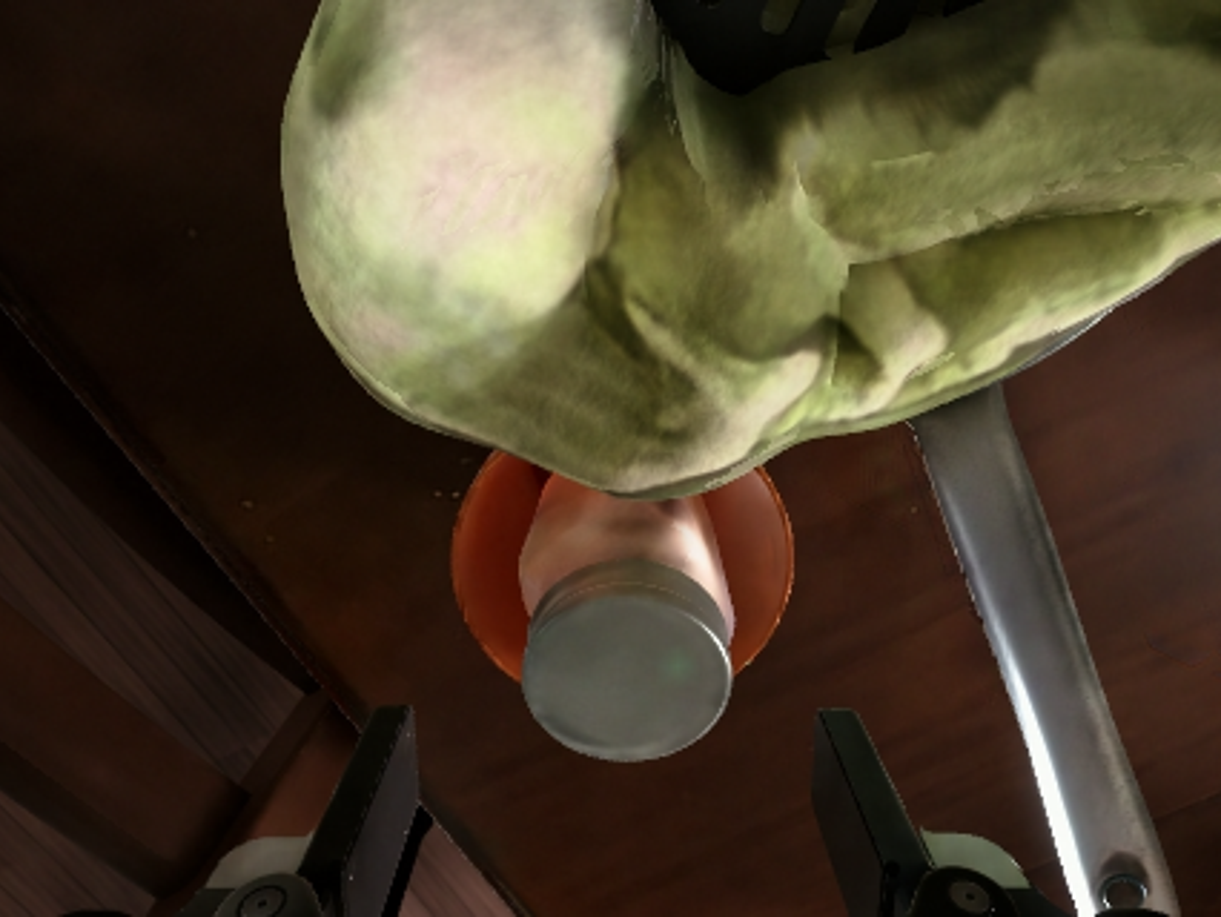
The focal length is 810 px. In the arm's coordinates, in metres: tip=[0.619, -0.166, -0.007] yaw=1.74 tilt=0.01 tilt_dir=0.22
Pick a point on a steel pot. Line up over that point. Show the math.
Steel pot: at (1067, 700)
Spot straight below the gripper: (617, 696)
Offset right in the picture ~ 0.107 m
Offset up in the picture ~ -0.020 m
Picture right, in the arm's axes = (cos(yaw), sin(yaw)) = (cos(1.74), sin(1.74)) = (-0.168, 0.986)
Picture up, in the arm's axes = (-sin(yaw), cos(yaw)) = (-0.986, -0.168)
Move = offset right * picture right + offset up * picture up = 0.107 * (-0.168, 0.986) + (-0.020) * (-0.986, -0.168) = (0.002, 0.109) m
Goal = tip + move = (0.619, -0.166) + (0.002, 0.109) = (0.621, -0.057) m
Distance to move = sqrt(0.002**2 + 0.109**2) = 0.109 m
Lined up before moving (within 0.02 m)? 0.109 >= 0.02, so no
